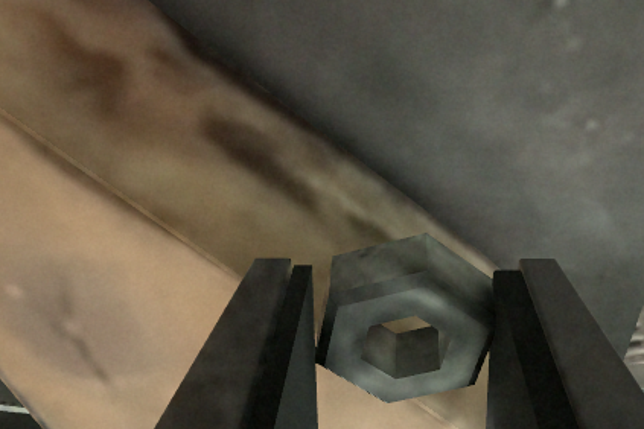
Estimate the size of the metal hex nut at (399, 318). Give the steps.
Real size ≈ 2.0 cm
Edges: (316, 336), (492, 300)
Size in pixels = √((492 − 316)² + (336 − 300)²) = 180 px
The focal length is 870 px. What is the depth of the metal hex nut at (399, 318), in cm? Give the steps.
Depth = focal length × real size / size in pixels = 870 × 2.0 / 180 = 9.7 cm
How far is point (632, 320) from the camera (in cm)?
19.4
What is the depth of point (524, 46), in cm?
15.0
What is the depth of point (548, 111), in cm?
15.9
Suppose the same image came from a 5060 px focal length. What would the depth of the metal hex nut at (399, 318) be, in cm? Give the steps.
Depth = focal length × real size / size in pixels = 5060 × 2.0 / 180 = 56.2 cm
